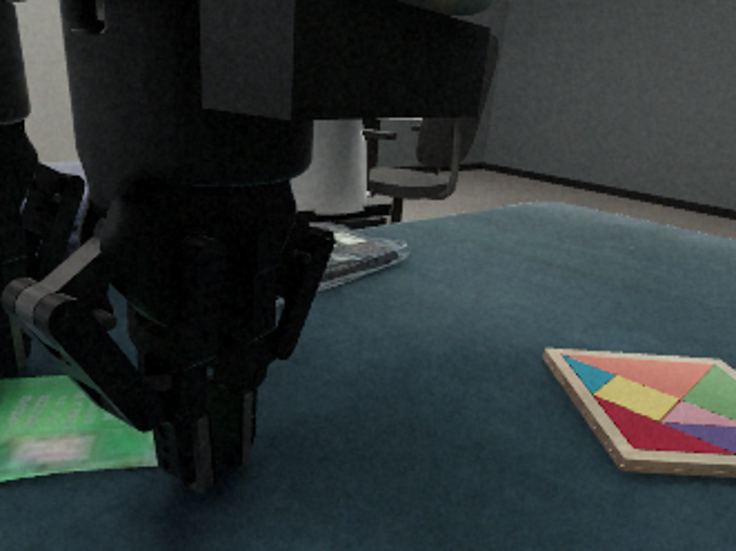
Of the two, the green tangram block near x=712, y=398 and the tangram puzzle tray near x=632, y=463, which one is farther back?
green tangram block

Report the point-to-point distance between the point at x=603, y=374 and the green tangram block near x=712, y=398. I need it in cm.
5.8

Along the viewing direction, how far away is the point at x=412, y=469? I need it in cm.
25.0

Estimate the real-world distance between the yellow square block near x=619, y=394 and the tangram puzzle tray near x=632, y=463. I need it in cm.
6.4

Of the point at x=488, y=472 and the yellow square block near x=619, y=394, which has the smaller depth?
point at x=488, y=472

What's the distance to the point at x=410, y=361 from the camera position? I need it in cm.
35.3

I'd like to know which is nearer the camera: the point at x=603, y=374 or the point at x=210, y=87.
point at x=210, y=87

